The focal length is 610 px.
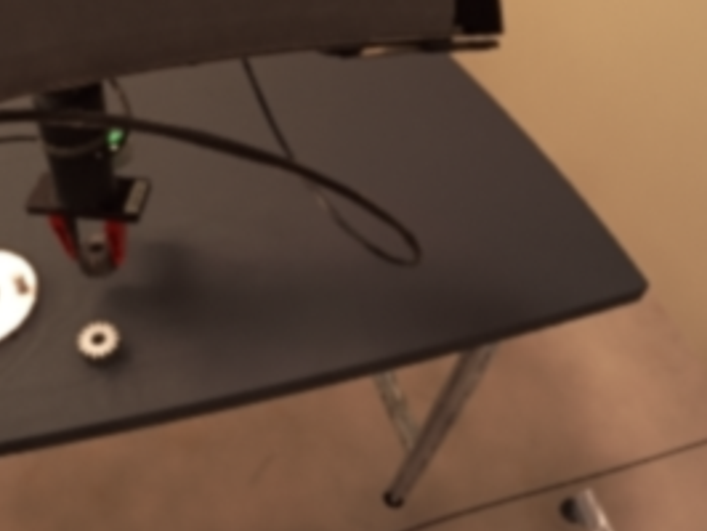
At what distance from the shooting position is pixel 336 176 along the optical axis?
0.794 meters

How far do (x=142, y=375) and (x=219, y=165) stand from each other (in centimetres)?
32.8

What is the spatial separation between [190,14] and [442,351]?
1.662 feet

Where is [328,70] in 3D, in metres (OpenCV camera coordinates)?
(-0.034, -0.323, 0.982)

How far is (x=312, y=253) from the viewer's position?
0.696 meters

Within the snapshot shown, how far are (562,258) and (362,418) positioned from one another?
0.964 metres

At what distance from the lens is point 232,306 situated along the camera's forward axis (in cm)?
62.9

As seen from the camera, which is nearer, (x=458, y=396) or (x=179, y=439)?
(x=458, y=396)

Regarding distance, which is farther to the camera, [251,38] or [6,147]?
[6,147]

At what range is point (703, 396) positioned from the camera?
180.7cm

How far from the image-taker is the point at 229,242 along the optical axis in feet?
2.263

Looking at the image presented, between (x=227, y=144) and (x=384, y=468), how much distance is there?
141.2 centimetres

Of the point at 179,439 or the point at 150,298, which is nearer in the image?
the point at 150,298

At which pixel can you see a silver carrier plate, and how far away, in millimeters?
(3, 317), 565 millimeters

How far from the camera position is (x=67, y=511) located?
127.8 cm

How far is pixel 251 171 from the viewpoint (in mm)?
780

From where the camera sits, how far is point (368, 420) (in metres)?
1.588

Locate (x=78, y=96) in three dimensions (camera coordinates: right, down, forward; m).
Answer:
(-0.204, -0.133, 0.421)
